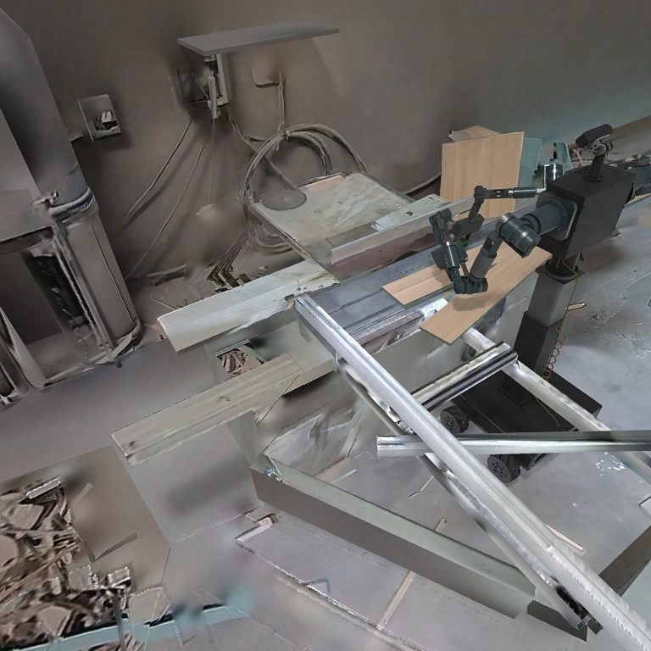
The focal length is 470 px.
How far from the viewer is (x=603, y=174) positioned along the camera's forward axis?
5.981 feet

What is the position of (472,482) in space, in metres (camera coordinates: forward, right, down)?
(1.476, 0.458, 0.490)

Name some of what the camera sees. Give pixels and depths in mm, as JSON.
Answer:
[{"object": "grey rip fence", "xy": [420, 212], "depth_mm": 2758}, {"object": "light wooden plank", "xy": [406, 295], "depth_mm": 2236}]

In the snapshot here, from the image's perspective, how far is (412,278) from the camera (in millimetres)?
2334

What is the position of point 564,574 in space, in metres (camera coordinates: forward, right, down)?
(1.262, 0.636, 0.663)

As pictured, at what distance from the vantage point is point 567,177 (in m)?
1.813

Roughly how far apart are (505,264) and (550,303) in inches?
13.32

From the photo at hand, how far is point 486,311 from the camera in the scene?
6.909 ft

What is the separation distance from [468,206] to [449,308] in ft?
3.173

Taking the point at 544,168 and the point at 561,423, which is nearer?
the point at 544,168

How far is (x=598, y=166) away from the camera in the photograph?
174.9 centimetres

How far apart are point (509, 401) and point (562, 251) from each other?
0.990 metres

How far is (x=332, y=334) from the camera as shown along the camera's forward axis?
197.8 cm

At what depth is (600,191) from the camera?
172.2 cm

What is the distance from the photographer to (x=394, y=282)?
231.4 centimetres

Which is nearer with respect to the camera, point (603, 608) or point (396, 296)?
point (603, 608)

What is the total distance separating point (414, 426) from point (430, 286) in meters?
0.841

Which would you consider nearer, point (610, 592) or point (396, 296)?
point (610, 592)
